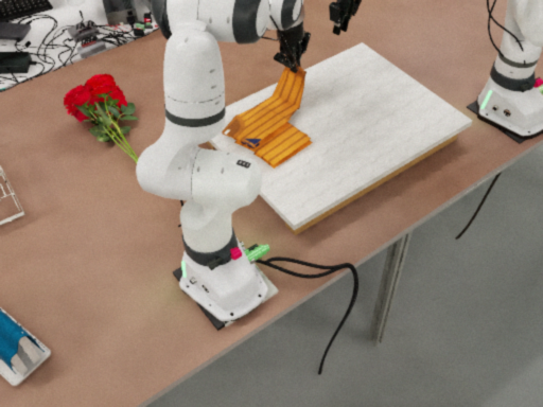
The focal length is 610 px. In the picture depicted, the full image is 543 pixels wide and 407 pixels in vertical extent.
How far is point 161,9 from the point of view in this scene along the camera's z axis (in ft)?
3.54

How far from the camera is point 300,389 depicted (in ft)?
6.76

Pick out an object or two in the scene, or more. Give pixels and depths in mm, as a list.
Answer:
- power brick (13,63): 2023 mm
- red flowers (94,89): 1756 mm

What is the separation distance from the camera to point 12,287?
1488mm

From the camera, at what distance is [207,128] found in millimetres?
1116

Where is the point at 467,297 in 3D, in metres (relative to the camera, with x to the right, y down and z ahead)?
(0.734, 0.352, 2.288)

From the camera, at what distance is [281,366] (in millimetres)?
2118

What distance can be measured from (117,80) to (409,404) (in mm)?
1446

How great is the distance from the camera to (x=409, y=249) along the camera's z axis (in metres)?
2.43

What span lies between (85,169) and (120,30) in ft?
2.27

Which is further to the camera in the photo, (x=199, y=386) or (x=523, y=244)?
(x=523, y=244)

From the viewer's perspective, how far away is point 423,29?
217.4 cm

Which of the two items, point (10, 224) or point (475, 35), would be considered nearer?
point (10, 224)

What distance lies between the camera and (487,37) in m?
2.14

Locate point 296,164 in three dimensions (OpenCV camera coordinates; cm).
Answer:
(6.7, -10.4, 163.7)

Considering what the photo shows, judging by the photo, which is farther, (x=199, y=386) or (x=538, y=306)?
(x=538, y=306)

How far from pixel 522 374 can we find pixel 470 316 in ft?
0.86

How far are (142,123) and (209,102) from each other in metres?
0.83
